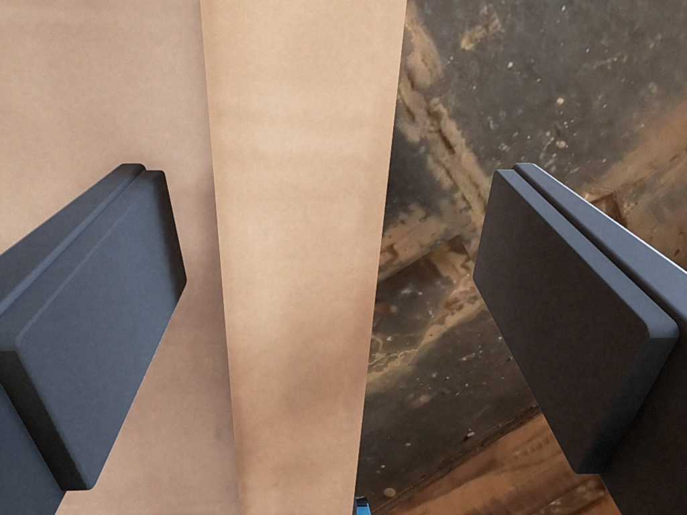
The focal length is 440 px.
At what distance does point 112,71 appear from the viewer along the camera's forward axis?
86mm

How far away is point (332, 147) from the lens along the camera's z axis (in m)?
0.064

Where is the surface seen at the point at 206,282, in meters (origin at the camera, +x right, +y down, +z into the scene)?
(-0.034, 0.006, 0.109)

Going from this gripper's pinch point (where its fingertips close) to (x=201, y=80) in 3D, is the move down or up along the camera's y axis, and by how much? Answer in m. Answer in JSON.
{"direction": "up", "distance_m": 0.031}

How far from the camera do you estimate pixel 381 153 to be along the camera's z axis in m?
0.065

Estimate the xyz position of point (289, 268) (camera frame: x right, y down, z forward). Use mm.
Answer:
(-9, 2, 72)

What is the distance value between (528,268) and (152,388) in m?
0.106

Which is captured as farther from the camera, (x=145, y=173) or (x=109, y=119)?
(x=109, y=119)

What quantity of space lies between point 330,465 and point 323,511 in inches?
0.62

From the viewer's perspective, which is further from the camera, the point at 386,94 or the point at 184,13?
the point at 184,13

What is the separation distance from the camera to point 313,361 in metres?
0.081

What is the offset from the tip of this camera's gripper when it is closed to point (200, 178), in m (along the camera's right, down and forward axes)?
(-0.030, -0.012, 0.020)

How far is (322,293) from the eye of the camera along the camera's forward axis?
0.075 m

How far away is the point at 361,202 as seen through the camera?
68mm

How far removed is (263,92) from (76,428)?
4.6cm

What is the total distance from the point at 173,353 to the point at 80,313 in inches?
3.03

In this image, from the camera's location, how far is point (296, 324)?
0.253 feet

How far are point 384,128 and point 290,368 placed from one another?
46 mm

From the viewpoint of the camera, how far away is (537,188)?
6.5cm

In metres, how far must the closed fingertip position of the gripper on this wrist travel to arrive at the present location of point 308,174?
0.015

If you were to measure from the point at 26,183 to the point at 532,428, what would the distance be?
974mm

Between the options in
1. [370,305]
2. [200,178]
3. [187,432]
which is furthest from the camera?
[187,432]

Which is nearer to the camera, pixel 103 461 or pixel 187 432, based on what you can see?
pixel 103 461

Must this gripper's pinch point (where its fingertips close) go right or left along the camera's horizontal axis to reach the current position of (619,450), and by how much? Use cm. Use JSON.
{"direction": "right", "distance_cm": 3.2}

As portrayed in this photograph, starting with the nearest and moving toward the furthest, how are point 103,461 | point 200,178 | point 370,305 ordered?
point 103,461 < point 370,305 < point 200,178

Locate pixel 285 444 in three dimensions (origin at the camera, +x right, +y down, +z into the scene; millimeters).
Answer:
(-12, 39, 90)

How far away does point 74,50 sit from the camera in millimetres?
83
